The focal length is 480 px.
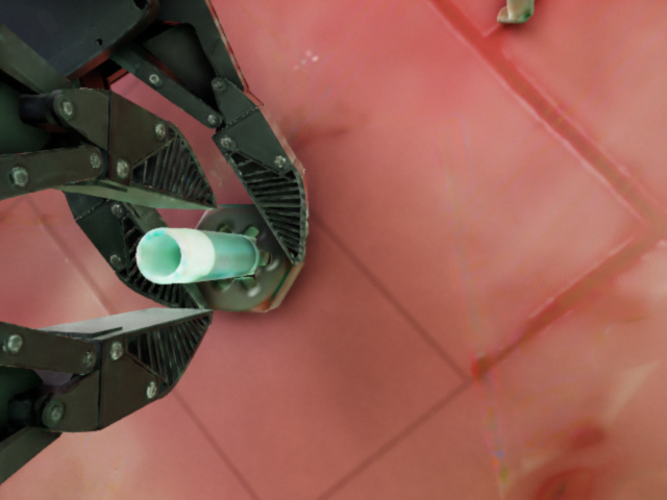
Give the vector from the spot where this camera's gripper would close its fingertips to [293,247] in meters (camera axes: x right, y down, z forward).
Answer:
(0.041, -0.011, 0.026)

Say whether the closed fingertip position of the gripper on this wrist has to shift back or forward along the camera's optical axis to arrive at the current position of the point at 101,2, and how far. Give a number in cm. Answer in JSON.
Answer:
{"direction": "back", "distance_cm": 2.0}

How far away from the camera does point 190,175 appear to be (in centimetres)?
17.0

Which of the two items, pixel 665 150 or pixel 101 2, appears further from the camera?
pixel 665 150

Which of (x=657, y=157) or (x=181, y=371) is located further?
(x=657, y=157)

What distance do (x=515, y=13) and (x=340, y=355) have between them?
18.6 cm

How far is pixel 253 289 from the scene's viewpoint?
236 millimetres

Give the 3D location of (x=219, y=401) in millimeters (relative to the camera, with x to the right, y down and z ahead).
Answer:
(-62, 83, 261)

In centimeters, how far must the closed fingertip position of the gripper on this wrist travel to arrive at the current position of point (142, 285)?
4.5

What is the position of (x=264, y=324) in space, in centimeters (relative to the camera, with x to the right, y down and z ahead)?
(-3.7, 4.0, 25.7)

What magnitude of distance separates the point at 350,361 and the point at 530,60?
175 mm

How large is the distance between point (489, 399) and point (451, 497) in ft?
0.174

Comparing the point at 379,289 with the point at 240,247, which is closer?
the point at 240,247

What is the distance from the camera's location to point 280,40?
25.7 cm

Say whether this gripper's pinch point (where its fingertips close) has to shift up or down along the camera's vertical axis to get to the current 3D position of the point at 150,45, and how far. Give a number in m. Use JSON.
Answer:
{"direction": "up", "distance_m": 0.097}

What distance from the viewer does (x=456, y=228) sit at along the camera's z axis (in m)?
0.240

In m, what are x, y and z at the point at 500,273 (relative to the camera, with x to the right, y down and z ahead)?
(0.083, 0.012, 0.237)

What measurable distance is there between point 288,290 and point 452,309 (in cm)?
8.5

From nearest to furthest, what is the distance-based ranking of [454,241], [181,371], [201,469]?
1. [181,371]
2. [454,241]
3. [201,469]

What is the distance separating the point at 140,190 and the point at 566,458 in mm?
225

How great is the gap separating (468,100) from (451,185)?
0.143ft

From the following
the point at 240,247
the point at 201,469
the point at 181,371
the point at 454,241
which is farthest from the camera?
the point at 201,469

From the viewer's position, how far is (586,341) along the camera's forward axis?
0.753 ft

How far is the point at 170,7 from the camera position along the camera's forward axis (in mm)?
195

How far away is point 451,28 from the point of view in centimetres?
24.2

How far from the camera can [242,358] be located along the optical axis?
0.851 feet

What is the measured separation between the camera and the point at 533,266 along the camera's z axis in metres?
0.234
